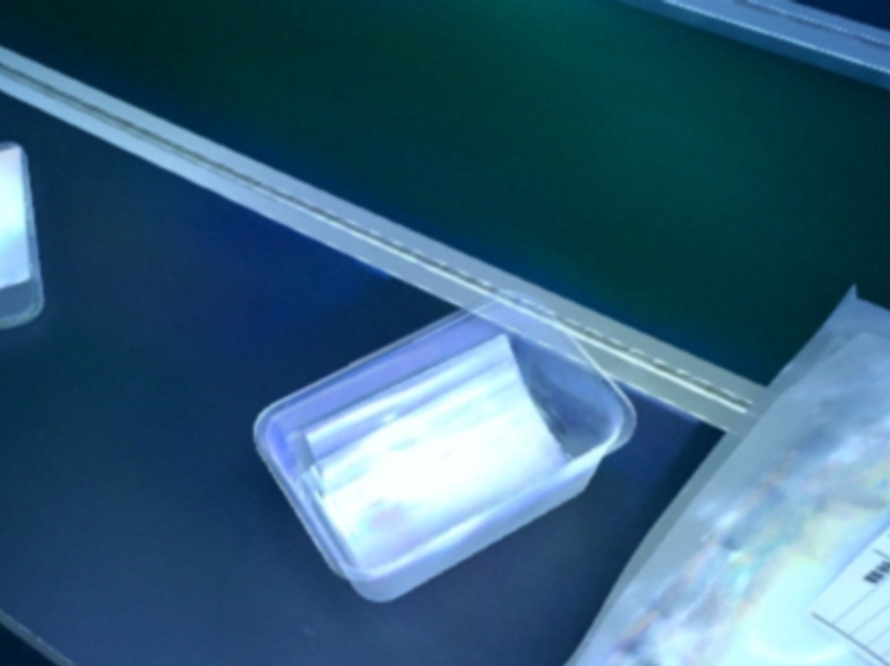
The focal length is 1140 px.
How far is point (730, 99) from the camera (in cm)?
80.8
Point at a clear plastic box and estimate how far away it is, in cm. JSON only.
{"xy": [534, 342], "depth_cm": 61.7}
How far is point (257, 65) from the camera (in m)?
0.869
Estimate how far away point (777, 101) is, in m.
0.804
